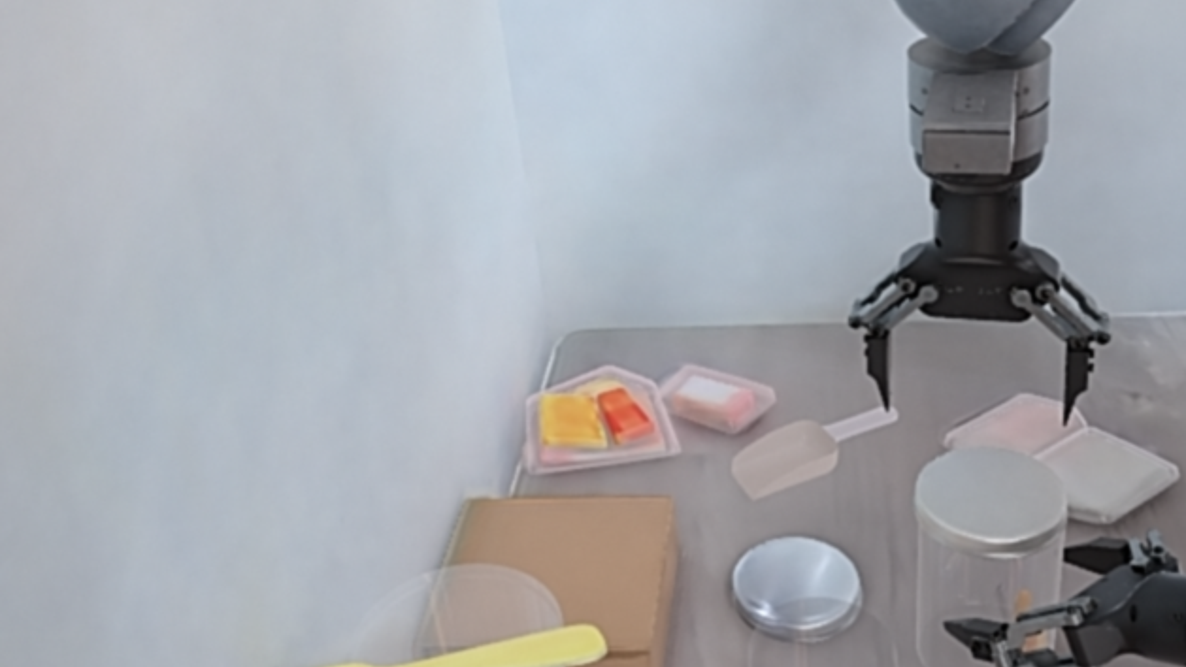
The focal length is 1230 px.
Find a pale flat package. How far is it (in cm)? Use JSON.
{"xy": [1105, 492], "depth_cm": 94.2}
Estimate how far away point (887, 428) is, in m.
1.066
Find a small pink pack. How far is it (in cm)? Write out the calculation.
Location: (696, 400)
Endpoints: (665, 382), (760, 414)
Apparent size = √((760 - 665)² + (414 - 382)²) = 100 px
Actual size ≈ 9.3 cm
Depth = focal length × actual size / apparent size = 1230 × 9.3 / 100 = 114.4 cm
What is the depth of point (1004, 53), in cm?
64.4
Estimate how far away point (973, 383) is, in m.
1.112
